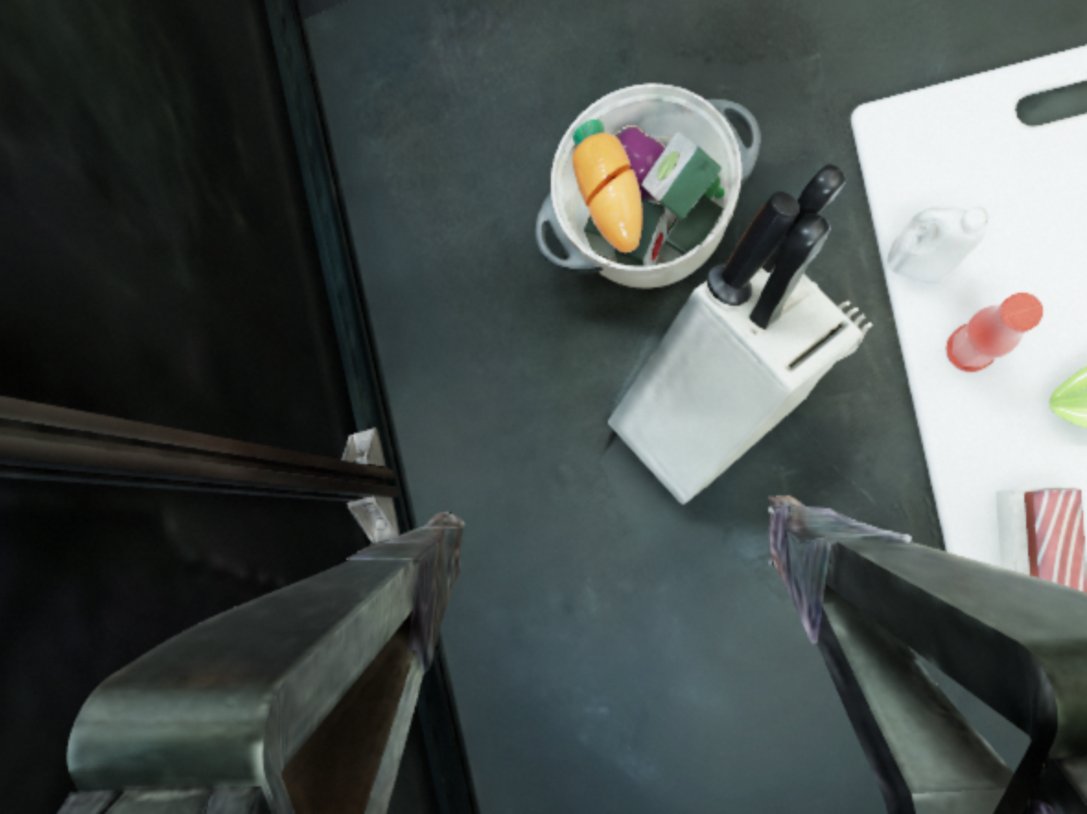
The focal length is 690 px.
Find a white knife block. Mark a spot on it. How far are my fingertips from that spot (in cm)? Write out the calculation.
Where the fingertips would meet: pixel (616, 522), depth ≈ 15.0 cm
White knife block: pixel (688, 411), depth ≈ 38.7 cm
Ahead = object depth - fingertip depth = 38.7 - 15.0 = 23.7 cm
Right of the fingertips ≈ 5.2 cm
Down from the fingertips ≈ -5.3 cm
Distance = √(ahead² + right² + down²) = √(23.7² + 5.2² + (-5.3)²) = 24.8 cm
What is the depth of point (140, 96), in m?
0.348
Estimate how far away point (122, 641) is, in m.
0.257
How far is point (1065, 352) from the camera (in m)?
0.428
